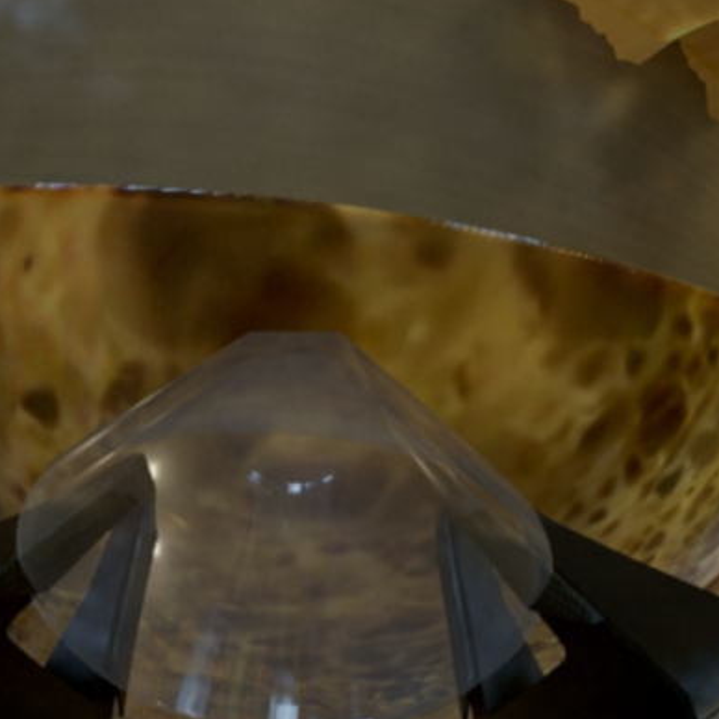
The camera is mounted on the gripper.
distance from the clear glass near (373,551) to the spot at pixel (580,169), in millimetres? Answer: ~1411 mm
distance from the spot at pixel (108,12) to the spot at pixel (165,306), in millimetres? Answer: ~1418 mm
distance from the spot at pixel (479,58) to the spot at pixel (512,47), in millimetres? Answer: ~138 mm
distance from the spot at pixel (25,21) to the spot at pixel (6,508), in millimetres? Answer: ~1651 mm
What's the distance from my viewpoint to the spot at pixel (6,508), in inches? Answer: Looks like 7.1 in.
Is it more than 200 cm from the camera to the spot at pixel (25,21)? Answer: No.
